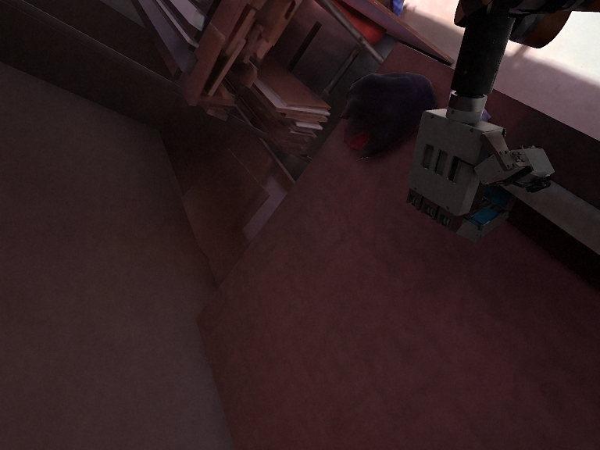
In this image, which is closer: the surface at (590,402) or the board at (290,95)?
The surface at (590,402) is closest.
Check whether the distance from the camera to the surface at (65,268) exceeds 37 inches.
Yes
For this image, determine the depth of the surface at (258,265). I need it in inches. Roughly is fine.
About 49 inches.
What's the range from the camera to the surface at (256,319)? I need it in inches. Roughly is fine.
It's 46 inches away.
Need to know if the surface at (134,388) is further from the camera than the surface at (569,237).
Yes
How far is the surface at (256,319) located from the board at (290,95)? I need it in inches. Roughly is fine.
About 39 inches.
